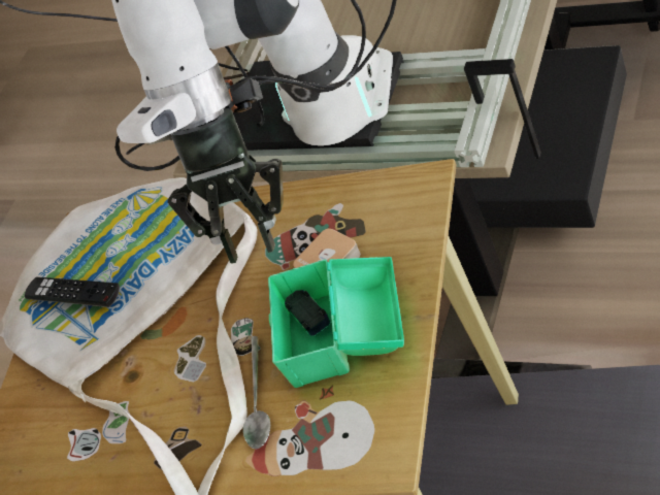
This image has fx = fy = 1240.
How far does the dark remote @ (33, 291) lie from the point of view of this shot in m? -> 1.72
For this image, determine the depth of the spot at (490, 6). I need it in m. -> 2.16
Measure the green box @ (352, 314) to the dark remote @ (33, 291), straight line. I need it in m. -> 0.50
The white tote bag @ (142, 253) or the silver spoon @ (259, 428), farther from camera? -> white tote bag
